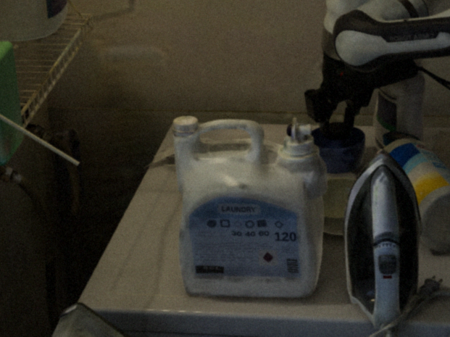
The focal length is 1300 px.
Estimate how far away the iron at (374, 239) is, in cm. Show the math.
Actual size ≈ 10.9 cm
Edges: (344, 242), (420, 236)
Apparent size = √((420 − 344)² + (242 − 236)²) = 76 px
Distance = focal length × actual size / apparent size = 1300 × 10.9 / 76 = 186.4 cm
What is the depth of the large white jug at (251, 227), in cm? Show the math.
Actual size ≈ 26.9 cm
Edges: (249, 120), (253, 297)
Apparent size = √((253 − 249)² + (297 − 120)²) = 177 px
Distance = focal length × actual size / apparent size = 1300 × 26.9 / 177 = 197.6 cm
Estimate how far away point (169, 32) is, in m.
2.607
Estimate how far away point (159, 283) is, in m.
2.019
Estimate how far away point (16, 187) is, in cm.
250.5
